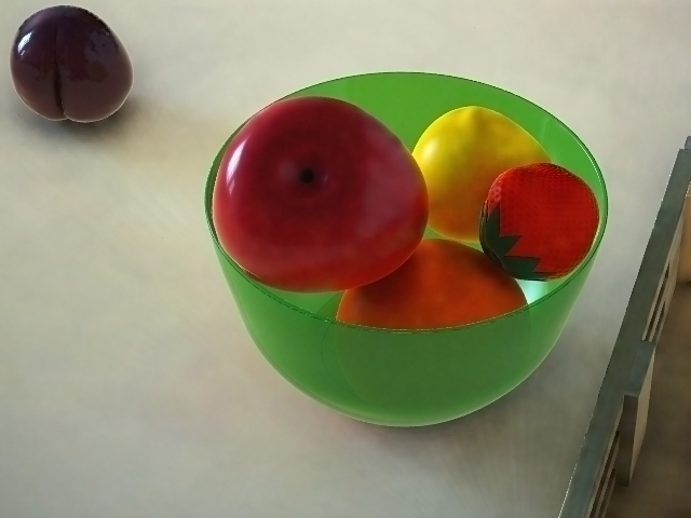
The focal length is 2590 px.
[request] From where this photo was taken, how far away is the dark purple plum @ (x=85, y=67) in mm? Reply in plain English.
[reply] Maybe 1119 millimeters.
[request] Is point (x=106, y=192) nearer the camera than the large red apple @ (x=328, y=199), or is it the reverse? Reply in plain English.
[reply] The large red apple @ (x=328, y=199) is closest.
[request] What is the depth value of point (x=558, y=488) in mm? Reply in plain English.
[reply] Its depth is about 989 millimeters.
